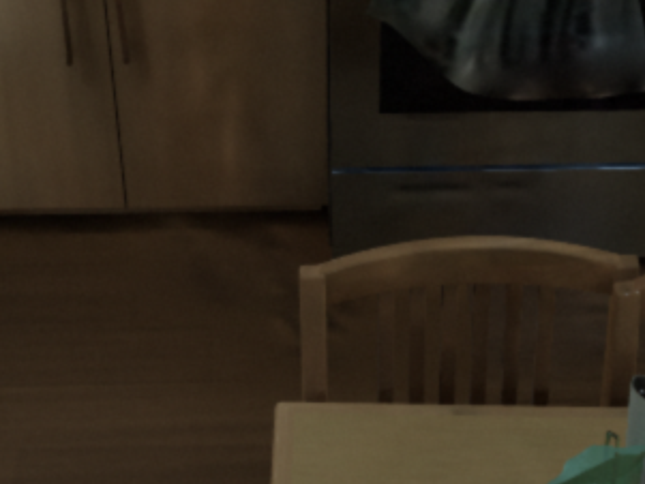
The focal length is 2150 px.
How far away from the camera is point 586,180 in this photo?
12.883 feet

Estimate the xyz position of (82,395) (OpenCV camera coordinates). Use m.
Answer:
(-0.431, 0.276, 3.885)

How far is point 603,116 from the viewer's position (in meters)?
3.817

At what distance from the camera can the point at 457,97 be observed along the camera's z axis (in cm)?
377.6

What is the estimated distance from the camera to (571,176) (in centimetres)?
391.8

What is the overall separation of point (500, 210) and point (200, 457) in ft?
2.376

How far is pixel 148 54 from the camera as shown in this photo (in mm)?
3828

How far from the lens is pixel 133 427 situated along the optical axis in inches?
150.80

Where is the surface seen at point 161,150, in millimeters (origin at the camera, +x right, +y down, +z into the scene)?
(-295, -167, 3991)

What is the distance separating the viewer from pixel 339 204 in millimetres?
3956

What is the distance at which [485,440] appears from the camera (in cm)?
281.1

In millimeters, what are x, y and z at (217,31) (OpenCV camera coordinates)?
(-183, -369, 3793)

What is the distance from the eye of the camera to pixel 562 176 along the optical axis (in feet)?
12.854

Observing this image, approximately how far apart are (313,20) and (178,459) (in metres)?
0.805

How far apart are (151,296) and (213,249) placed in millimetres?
168

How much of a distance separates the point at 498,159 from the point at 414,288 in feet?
3.250
